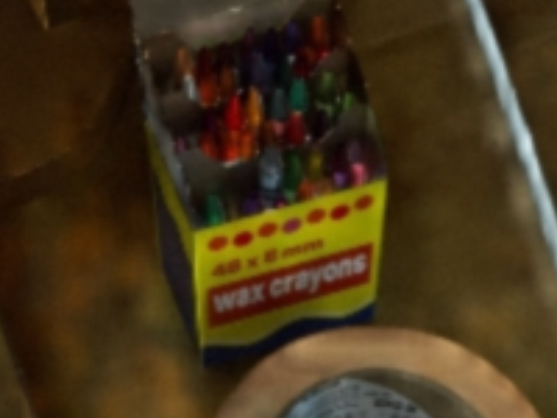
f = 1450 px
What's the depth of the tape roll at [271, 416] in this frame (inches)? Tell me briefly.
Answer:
19 inches or so.
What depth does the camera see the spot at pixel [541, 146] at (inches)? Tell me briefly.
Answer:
25 inches.
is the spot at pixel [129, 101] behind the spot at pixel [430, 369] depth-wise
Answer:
yes
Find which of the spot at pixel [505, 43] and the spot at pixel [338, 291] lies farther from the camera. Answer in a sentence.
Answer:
It would be the spot at pixel [505, 43].
